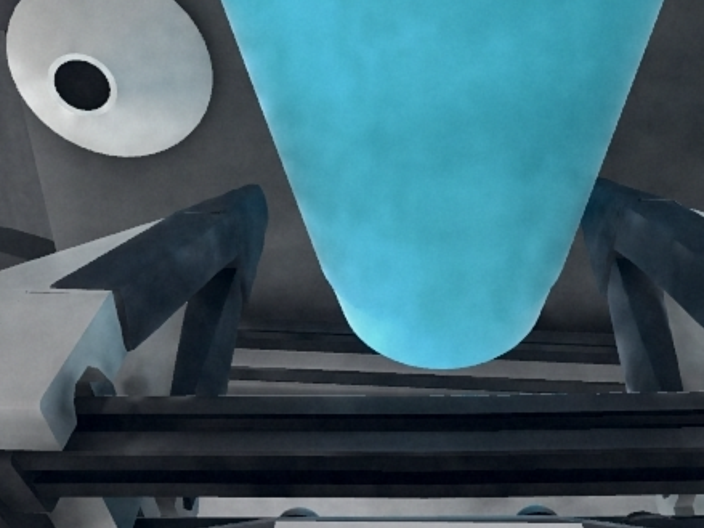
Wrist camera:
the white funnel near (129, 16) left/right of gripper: left
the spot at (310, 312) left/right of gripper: left
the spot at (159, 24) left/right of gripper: left
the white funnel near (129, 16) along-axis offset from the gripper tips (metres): 0.037
